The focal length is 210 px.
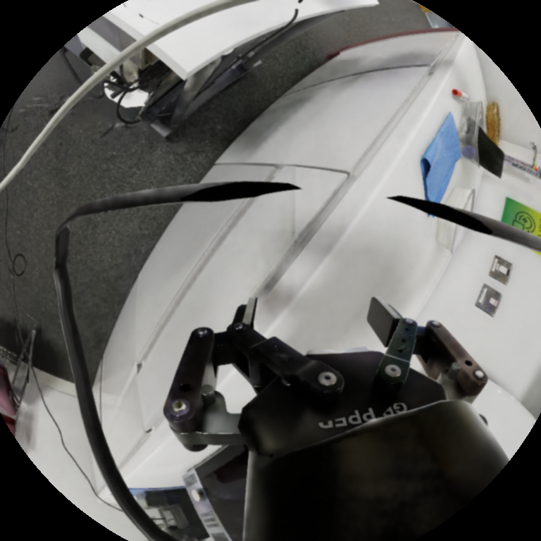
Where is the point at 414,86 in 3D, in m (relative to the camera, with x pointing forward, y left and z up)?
(0.230, -0.285, 0.365)

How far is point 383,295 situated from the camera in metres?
0.334

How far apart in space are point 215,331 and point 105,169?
914 millimetres

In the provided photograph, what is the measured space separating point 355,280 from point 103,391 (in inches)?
44.53

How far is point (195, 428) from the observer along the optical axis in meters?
0.054

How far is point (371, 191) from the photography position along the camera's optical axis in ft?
0.686

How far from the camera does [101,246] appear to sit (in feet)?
2.571

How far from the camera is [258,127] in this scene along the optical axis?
65.6 cm

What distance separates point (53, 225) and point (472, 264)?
5.683 feet

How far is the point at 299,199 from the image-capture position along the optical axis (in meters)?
0.292

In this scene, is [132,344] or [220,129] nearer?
[132,344]

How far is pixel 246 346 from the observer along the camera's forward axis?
3.56 inches

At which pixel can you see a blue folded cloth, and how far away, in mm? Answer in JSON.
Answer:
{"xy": [437, 182], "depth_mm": 267}

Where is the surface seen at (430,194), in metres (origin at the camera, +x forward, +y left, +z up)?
(0.266, -0.268, 0.128)

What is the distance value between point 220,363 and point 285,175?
332mm

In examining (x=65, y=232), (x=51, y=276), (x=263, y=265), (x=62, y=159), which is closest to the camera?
(x=65, y=232)

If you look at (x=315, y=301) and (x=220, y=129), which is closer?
(x=315, y=301)

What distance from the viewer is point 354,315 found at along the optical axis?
1.001 feet
